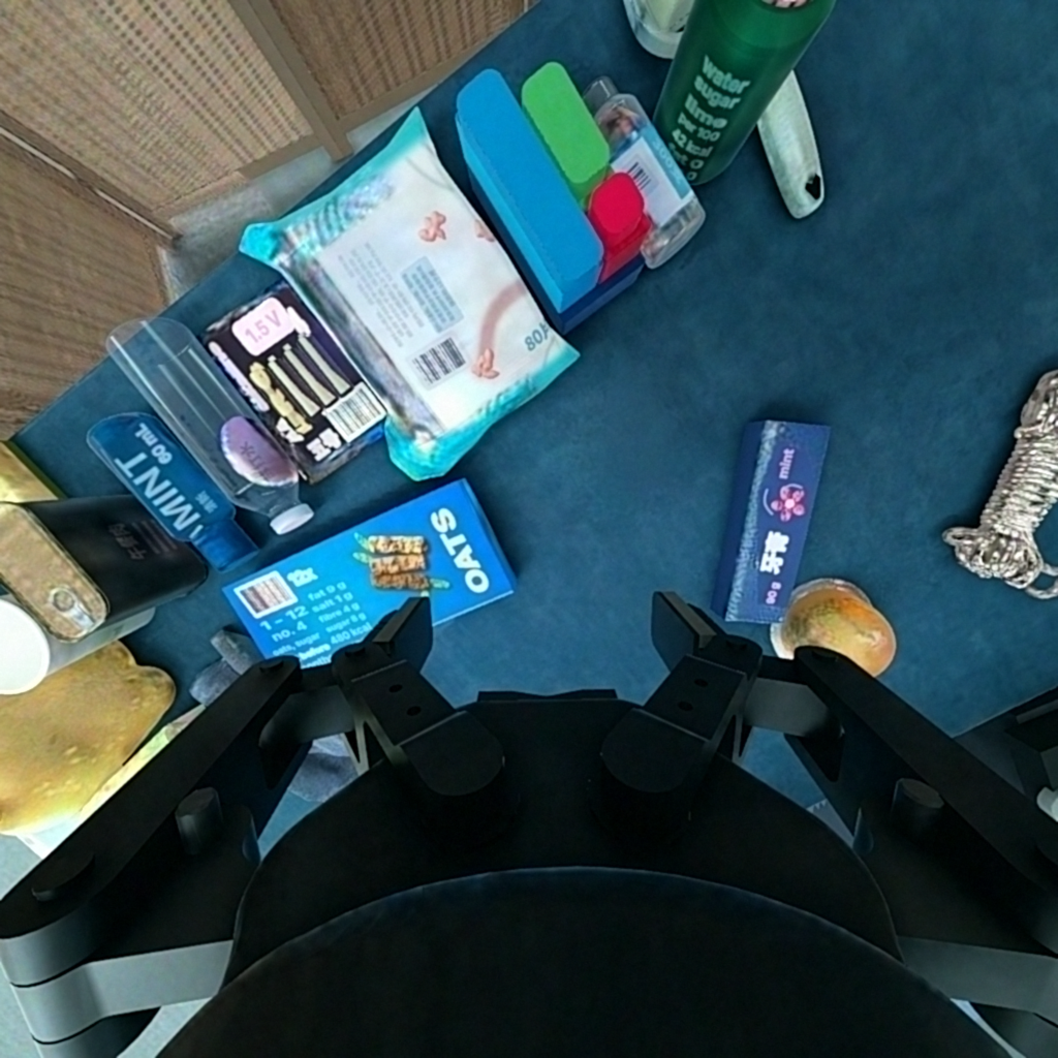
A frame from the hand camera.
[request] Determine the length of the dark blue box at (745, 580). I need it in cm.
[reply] 16.0
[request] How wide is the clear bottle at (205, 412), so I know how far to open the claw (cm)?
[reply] 5.2
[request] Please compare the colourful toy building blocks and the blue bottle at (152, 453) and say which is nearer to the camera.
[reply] colourful toy building blocks
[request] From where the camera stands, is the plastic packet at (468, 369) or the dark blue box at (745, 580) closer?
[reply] plastic packet
